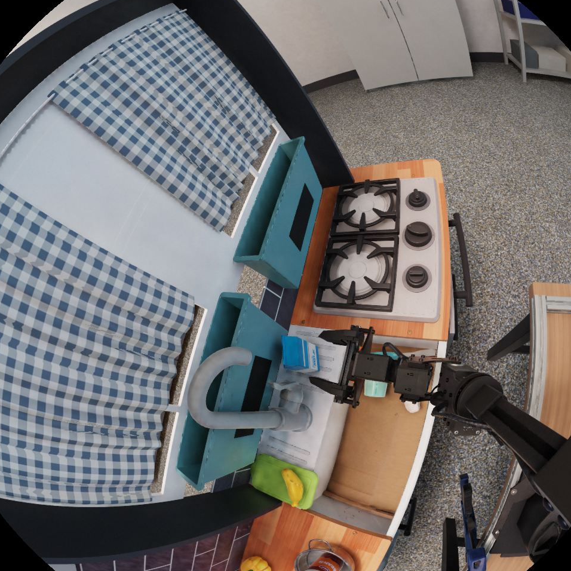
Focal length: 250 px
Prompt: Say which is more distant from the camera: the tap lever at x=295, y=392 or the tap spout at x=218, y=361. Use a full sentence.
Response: Between the tap lever at x=295, y=392 and the tap spout at x=218, y=361, the object deeper in the scene is the tap lever.

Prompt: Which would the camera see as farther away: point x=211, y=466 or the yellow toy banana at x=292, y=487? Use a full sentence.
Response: As for point x=211, y=466 and the yellow toy banana at x=292, y=487, the farther away is the yellow toy banana at x=292, y=487.

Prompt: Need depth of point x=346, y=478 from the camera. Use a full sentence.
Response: Relative to the camera, point x=346, y=478 sits at a depth of 37.5 cm.

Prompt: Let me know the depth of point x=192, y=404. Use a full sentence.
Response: Point x=192, y=404 lies at roughly 20.7 cm from the camera.

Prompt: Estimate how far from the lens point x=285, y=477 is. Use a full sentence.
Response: Point x=285, y=477 lies at roughly 31.0 cm from the camera.

